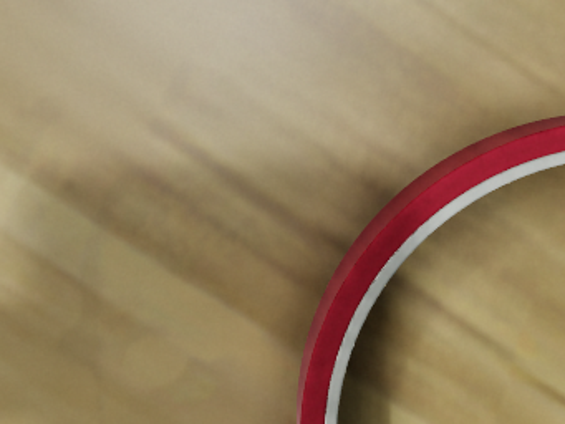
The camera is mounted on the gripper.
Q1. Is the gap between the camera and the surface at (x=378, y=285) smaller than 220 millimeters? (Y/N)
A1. Y.

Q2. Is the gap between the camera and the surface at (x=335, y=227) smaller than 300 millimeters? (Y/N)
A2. Y.

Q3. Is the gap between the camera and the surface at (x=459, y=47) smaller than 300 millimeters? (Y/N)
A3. Y.

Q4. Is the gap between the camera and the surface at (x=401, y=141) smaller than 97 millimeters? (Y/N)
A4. N.

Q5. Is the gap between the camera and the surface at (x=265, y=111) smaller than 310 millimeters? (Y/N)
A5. Y.

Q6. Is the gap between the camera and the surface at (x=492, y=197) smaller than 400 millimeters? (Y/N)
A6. Y.

